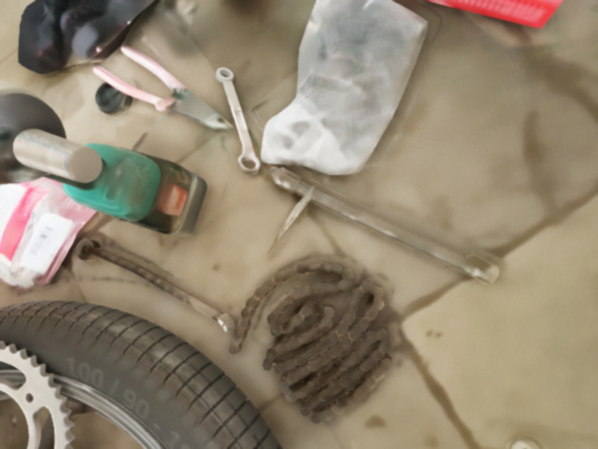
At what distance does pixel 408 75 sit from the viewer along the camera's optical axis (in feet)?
1.204

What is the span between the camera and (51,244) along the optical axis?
0.424 m

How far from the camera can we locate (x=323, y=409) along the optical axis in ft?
1.173

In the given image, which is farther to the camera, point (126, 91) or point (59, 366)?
point (126, 91)

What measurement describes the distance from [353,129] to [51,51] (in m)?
0.395

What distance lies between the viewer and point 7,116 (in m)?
0.183

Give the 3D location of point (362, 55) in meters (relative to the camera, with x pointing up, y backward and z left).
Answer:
(0.172, -0.364, -0.064)

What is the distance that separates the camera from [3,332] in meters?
0.345

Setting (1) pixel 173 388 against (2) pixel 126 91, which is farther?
(2) pixel 126 91

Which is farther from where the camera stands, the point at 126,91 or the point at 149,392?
the point at 126,91

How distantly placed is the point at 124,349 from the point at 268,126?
26.1 cm

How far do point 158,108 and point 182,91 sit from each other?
1.38 inches

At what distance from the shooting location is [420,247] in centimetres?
34.7

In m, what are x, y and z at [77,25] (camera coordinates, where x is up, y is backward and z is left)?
(0.236, -0.423, 0.264)

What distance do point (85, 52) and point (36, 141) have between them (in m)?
0.323

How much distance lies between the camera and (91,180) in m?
0.194

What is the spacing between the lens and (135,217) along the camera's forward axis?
34.6cm
